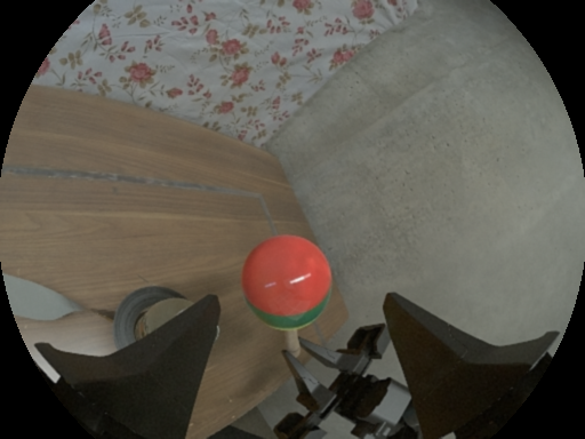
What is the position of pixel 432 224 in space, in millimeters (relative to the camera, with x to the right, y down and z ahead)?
(443, 16, 539)

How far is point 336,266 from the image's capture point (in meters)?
0.716

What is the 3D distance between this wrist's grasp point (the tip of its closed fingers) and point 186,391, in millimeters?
63

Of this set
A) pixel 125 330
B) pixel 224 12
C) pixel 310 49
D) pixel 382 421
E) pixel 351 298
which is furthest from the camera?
pixel 351 298

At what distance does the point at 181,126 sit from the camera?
0.484 metres

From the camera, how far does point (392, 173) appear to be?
61.7cm

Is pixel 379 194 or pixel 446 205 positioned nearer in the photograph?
pixel 446 205

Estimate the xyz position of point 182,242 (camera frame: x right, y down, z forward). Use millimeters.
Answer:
(-207, 44, 342)

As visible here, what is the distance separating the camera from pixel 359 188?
68.1 centimetres

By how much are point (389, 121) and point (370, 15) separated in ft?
1.309

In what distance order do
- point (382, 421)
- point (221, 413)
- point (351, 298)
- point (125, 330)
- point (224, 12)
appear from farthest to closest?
point (351, 298) > point (224, 12) > point (221, 413) > point (125, 330) > point (382, 421)

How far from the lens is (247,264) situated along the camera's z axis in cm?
10.6

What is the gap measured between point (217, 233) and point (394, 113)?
70.1 cm

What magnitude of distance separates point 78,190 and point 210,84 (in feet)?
1.475

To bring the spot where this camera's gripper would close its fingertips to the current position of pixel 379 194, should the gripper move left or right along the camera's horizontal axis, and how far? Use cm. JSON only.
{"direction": "right", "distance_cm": 29.0}

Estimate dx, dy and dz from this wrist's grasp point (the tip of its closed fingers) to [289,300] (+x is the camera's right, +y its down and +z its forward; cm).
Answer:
(-0.6, -0.1, 0.5)

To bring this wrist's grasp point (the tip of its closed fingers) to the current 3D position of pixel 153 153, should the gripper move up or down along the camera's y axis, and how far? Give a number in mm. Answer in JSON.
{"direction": "up", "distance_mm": 189}

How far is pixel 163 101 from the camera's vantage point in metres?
0.429

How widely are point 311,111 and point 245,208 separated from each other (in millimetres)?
552

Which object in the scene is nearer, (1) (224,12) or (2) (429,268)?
(1) (224,12)

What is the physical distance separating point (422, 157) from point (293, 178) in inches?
20.10

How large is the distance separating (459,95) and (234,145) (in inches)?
33.48

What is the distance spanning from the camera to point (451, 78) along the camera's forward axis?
46.3cm

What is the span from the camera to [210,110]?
21.73 inches

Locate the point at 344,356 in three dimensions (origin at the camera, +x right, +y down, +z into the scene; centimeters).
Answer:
(5.7, 15.1, 18.5)

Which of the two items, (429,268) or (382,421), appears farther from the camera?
(429,268)

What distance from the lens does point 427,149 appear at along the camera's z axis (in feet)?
1.792
